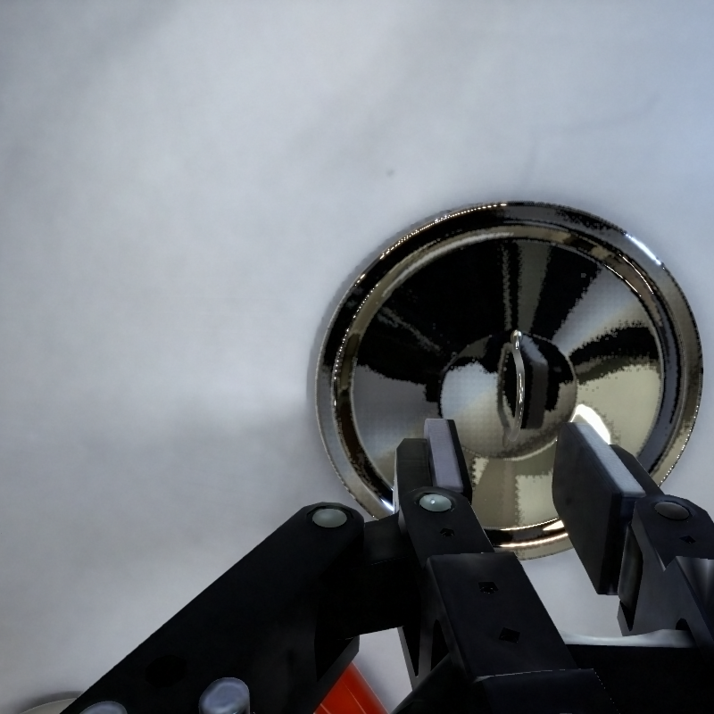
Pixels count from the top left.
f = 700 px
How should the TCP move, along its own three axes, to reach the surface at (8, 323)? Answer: 12.3 centimeters left, 2.7 centimeters up and 2.2 centimeters forward
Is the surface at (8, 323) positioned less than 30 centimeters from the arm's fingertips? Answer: yes
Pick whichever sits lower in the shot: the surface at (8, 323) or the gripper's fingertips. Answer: the gripper's fingertips
